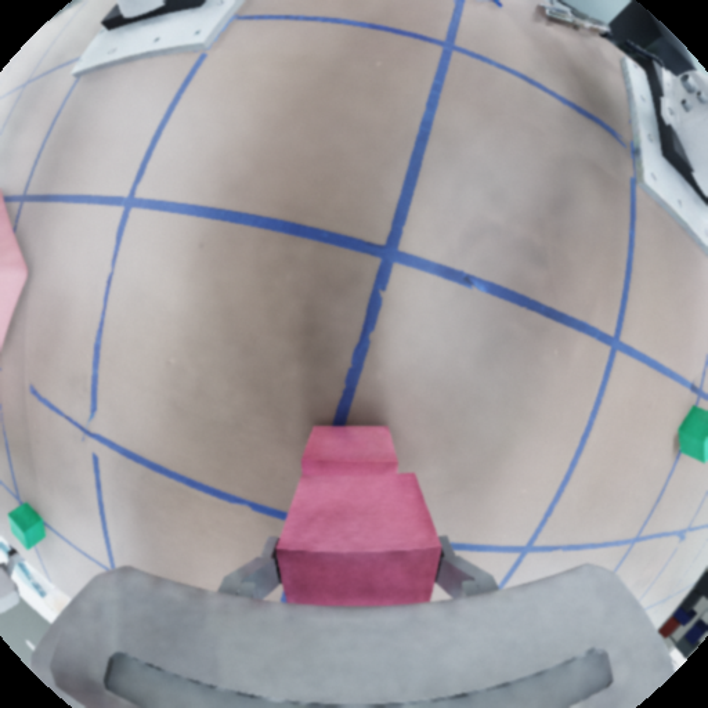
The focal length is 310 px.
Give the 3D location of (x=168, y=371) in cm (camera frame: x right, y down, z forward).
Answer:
(-15.9, 1.5, 23.4)

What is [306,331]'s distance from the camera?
23.0cm

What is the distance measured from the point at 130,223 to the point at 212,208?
0.291 ft

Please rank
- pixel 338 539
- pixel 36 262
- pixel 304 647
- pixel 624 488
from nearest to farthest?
pixel 304 647, pixel 338 539, pixel 36 262, pixel 624 488

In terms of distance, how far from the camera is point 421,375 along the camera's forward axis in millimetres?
235

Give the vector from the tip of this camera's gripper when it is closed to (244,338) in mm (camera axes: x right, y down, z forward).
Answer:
(-87, -106, 101)

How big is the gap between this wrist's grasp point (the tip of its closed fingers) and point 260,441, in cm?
13.8

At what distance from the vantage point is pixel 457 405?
0.238 meters

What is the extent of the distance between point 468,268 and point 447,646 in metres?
0.232

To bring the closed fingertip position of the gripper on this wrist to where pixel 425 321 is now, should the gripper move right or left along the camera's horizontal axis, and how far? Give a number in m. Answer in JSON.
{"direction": "right", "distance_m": 0.052}

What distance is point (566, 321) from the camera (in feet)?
0.752

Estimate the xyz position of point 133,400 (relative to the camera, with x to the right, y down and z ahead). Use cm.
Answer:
(-20.5, 4.3, 23.7)

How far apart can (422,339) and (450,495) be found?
14.2 cm

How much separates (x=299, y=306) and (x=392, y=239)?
8.5cm

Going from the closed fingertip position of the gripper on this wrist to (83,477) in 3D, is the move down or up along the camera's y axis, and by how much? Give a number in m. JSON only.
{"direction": "down", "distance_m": 0.053}

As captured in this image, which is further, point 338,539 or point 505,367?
point 505,367

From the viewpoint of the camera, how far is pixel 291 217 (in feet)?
0.718

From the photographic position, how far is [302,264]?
224 millimetres

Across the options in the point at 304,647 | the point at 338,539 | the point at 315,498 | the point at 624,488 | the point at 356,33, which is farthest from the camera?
the point at 624,488

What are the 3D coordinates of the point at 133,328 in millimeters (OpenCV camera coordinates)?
(-196, -23, 229)

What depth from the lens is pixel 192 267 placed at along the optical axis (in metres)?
0.223

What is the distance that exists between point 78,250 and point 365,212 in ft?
0.954

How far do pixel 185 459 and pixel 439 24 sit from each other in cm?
51.1

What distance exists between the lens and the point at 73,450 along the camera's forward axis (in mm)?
246

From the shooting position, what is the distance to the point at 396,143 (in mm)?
210

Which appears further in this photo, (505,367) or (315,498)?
(505,367)

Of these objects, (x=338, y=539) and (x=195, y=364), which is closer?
(x=338, y=539)
